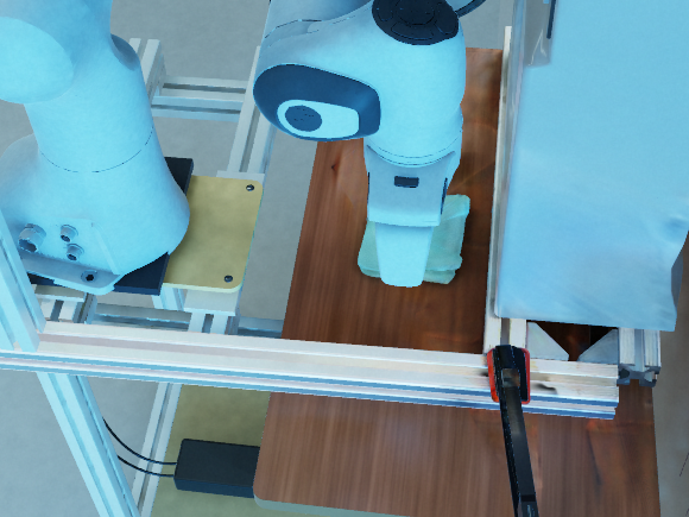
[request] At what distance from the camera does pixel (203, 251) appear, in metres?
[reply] 1.23 m.
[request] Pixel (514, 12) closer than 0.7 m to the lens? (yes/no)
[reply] No.
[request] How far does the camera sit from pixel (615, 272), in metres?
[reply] 1.10 m.
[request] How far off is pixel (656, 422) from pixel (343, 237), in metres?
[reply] 0.42 m.
